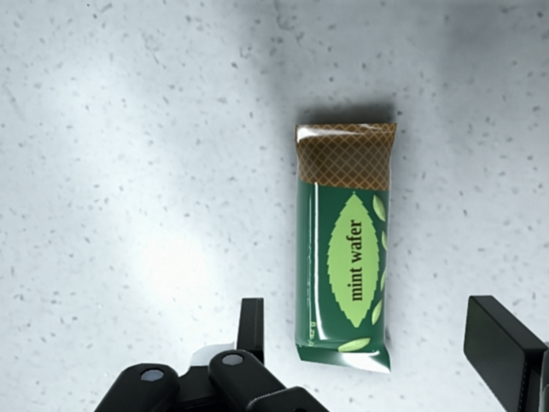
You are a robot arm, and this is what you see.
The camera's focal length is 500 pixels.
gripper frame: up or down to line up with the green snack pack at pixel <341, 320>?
The gripper should go down.
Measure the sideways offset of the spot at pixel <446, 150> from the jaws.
From here, 5.3cm to the right.
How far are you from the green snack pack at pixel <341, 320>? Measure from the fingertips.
That's about 7.4cm.
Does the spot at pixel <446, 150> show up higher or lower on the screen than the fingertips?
In the image, the spot at pixel <446, 150> appears higher than the fingertips.
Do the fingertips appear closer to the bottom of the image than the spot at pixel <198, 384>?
No.
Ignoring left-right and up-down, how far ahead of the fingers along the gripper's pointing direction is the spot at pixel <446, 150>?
Approx. 8.5cm.
